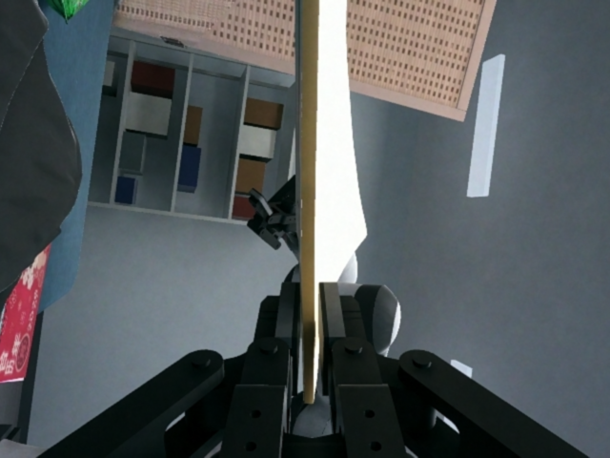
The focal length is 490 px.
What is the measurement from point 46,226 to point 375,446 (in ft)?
1.547

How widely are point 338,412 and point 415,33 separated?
1.320m

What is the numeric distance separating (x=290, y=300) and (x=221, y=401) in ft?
0.142

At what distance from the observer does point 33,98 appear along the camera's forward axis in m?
0.463

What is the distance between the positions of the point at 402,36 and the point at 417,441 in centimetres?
129.1

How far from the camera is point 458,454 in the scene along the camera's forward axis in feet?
0.389

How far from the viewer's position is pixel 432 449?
129 mm

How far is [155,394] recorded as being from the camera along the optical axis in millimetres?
120

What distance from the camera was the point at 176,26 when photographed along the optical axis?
1.118m

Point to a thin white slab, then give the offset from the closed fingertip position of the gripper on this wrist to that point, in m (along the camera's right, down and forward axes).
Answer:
(327, 107), offset (0.009, -0.087, 0.050)

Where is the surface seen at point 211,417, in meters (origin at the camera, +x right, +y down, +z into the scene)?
(-0.026, 0.051, 0.132)

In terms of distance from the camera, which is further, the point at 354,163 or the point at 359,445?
the point at 354,163

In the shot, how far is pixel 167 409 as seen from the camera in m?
0.116

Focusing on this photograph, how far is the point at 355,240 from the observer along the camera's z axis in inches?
11.11

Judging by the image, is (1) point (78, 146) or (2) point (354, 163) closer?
(2) point (354, 163)

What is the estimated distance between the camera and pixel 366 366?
13.0 centimetres

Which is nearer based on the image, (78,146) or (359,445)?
(359,445)

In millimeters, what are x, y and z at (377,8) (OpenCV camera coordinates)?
(186, -561, 1234)
